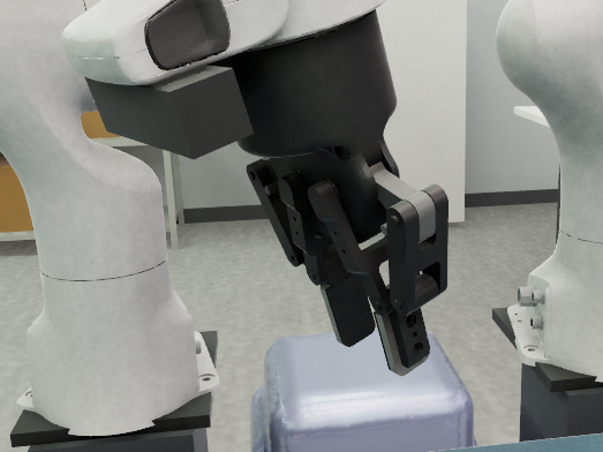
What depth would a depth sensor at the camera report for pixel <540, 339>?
Depth: 850 mm.
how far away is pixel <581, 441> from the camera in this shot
I'd say 677 mm.
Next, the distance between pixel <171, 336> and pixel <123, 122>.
The distance is about 450 mm.
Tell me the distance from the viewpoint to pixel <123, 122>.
It's about 339 mm away.
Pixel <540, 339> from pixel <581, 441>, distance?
I'd say 186 mm.
